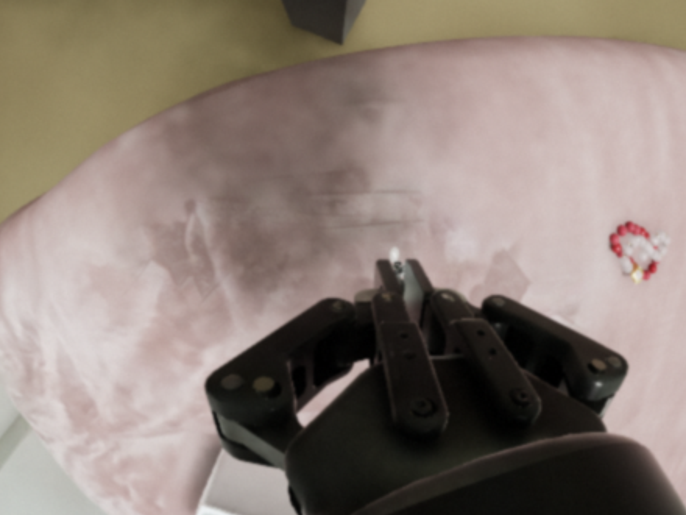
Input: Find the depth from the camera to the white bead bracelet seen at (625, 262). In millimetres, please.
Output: 240
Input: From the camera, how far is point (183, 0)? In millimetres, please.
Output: 602
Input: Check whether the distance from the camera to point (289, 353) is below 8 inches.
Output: yes
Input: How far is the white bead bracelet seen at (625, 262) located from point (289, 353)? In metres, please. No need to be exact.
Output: 0.30
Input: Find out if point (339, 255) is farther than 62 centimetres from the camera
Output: no
